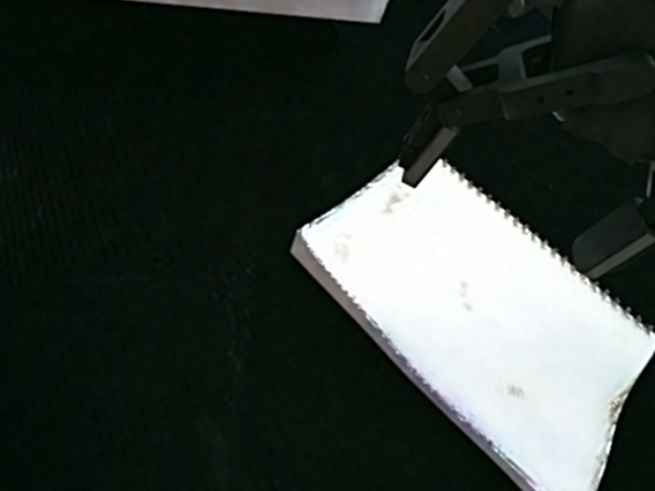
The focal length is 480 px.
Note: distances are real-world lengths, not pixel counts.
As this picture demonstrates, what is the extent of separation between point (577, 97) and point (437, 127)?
51 mm

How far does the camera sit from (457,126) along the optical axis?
0.180 meters

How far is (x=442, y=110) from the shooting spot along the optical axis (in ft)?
0.579

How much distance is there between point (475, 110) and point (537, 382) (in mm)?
198

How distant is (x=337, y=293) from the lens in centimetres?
29.5

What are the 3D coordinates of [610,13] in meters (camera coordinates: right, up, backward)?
(0.085, 0.071, -0.138)

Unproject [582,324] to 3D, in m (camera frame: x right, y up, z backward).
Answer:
(0.171, -0.048, -0.331)

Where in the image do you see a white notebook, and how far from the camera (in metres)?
(526, 319), 0.326 metres

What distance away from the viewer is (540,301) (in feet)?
1.094

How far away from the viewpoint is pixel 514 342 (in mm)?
315

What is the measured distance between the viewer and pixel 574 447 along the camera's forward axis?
28.6cm

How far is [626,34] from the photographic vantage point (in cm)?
14.1

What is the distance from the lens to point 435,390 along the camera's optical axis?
0.279m
